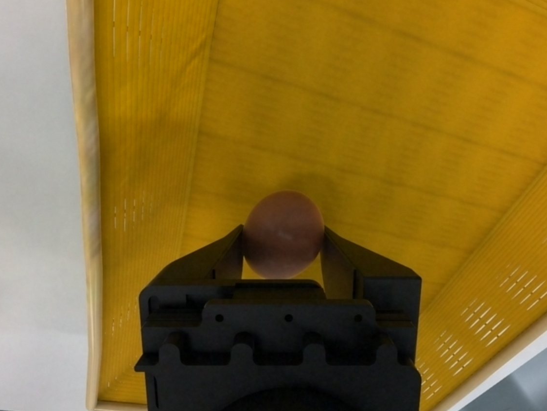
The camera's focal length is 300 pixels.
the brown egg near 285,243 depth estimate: 5.9 inches
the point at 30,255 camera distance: 10.2 inches
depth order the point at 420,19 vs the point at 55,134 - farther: The point at 55,134
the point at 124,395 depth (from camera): 10.6 inches
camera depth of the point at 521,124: 7.9 inches
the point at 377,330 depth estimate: 3.4 inches
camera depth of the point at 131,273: 8.2 inches
